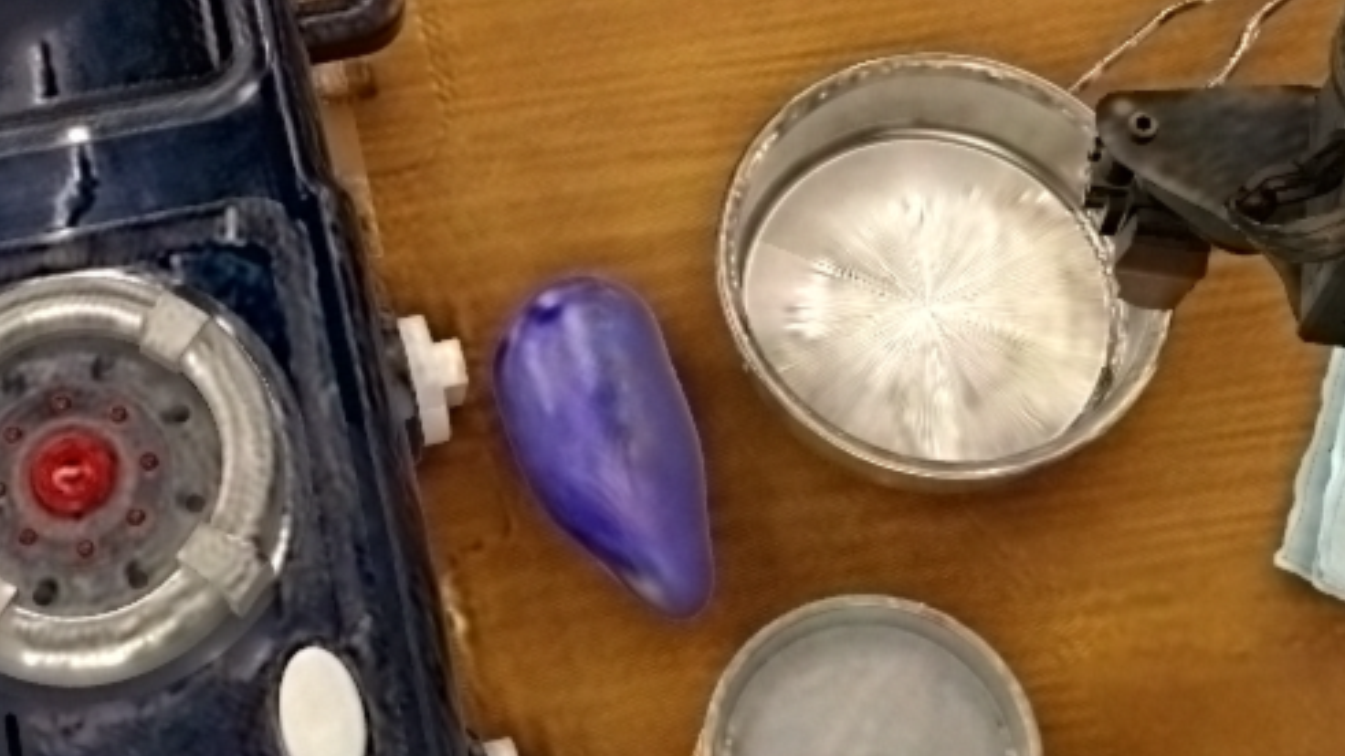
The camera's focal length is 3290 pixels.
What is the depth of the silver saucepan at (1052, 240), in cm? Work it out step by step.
Actual size ≈ 8.6 cm
Opposite edges: (998, 60), (1109, 429)
Size in the image = √((1109 − 998)² + (429 − 60)²) = 385 px
Distance from the camera = focal length × actual size / size in the image = 3290 × 8.6 / 385 = 73.5 cm
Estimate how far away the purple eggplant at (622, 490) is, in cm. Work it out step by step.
Actual size ≈ 7.5 cm
Opposite edges: (547, 285), (670, 618)
Size in the image = √((670 − 547)² + (618 − 285)²) = 355 px
Distance from the camera = focal length × actual size / size in the image = 3290 × 7.5 / 355 = 69.5 cm
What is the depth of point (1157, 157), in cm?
59.7
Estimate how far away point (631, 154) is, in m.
0.753
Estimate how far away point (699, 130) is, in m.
0.755
